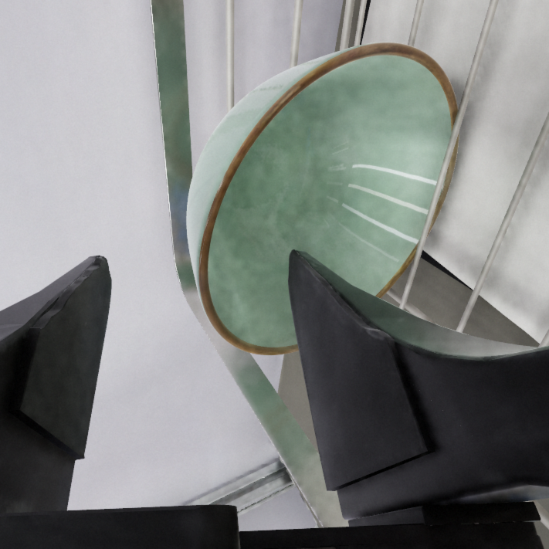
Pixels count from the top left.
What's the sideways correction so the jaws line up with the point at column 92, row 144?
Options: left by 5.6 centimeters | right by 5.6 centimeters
left by 5.6 centimeters
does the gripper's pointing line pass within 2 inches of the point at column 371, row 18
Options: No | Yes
No
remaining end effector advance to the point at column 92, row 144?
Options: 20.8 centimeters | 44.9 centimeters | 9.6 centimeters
9.6 centimeters
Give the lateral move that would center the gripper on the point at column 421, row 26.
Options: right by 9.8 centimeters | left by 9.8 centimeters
right by 9.8 centimeters
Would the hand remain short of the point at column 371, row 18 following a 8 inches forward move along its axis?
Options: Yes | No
No
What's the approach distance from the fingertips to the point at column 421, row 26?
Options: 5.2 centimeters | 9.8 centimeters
9.8 centimeters
